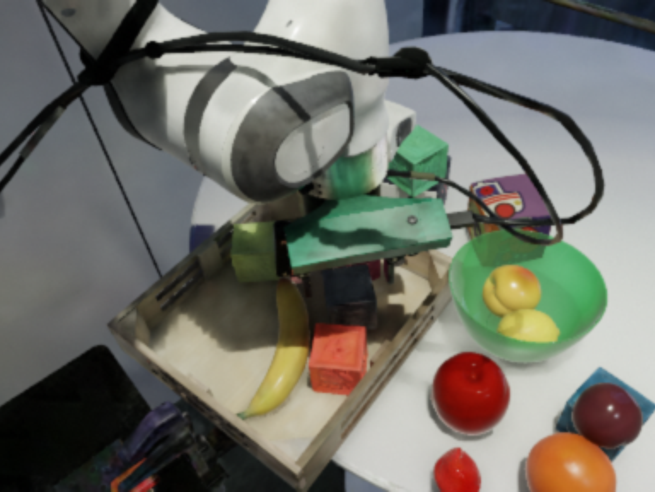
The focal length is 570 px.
**Let me know the depth of the red apple at (459,392). (Unit: mm) Just the number.**
533

**Let me know the depth of the small red fruit at (464,477). (Unit: mm) Just the number.**
503

**Let me know the depth of the banana at (275,381). (Unit: mm) Just the number.**
586

**Let me know the depth of the dark red toy plum at (606,415). (Unit: mm) Just the number.**
478

**Let me know the depth of pixel (197,257). (Unit: mm) Just the number.**
701

